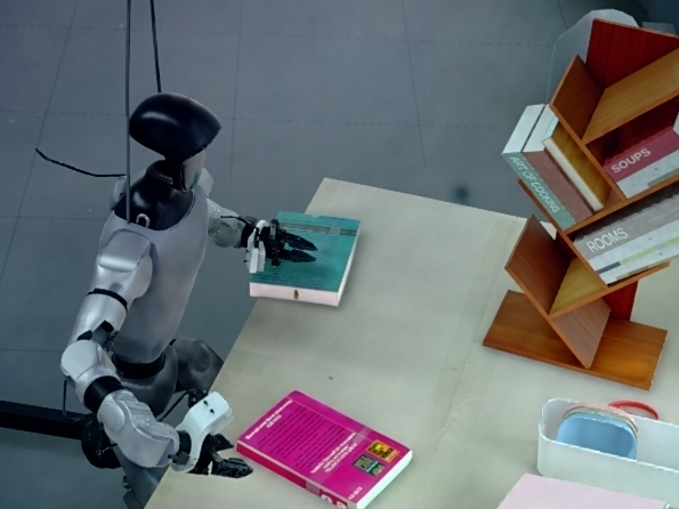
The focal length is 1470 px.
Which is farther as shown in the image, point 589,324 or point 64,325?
point 64,325

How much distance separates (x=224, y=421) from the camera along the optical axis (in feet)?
6.835

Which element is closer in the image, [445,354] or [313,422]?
[313,422]

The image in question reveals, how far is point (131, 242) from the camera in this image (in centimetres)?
228.9

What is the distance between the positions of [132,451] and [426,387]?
26.36 inches

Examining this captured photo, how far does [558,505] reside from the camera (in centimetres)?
223.5

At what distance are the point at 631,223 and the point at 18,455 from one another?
169.2 centimetres

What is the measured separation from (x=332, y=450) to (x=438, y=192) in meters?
2.172

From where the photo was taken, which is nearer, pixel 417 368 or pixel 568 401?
pixel 568 401

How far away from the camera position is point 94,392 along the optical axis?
2.103 m

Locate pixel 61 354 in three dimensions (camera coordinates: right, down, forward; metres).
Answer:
(-0.707, 0.254, 3.724)

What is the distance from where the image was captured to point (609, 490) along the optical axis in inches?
92.03

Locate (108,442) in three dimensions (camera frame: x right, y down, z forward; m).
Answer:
(-0.393, 0.320, 2.503)

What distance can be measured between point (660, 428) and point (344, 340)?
0.588 metres

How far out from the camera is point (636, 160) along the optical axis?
2.298 meters

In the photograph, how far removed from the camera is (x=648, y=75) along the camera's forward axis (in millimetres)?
2340

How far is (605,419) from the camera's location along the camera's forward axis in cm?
229.7
